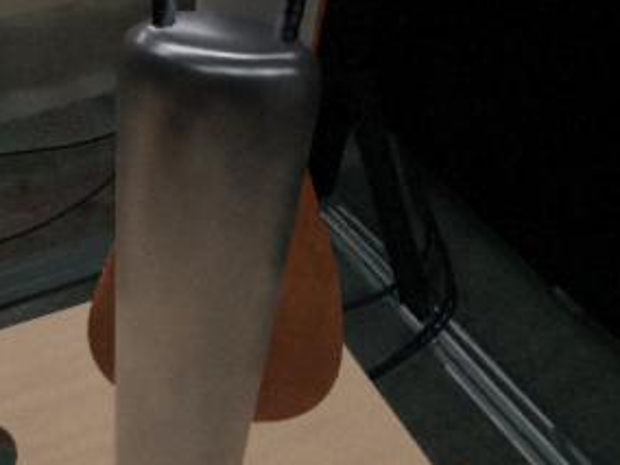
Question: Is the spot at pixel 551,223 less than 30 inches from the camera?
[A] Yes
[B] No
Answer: [B] No

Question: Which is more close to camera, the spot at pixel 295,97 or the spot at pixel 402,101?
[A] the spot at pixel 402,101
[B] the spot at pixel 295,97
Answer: [B] the spot at pixel 295,97

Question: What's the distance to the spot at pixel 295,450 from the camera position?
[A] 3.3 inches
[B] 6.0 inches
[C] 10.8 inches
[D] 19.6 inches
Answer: [D] 19.6 inches

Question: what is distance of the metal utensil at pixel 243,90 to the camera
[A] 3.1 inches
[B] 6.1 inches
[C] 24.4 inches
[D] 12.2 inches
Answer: [A] 3.1 inches

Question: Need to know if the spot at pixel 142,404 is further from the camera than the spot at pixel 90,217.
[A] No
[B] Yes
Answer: [A] No

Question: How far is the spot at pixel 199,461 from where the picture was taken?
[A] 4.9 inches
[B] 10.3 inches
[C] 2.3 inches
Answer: [A] 4.9 inches

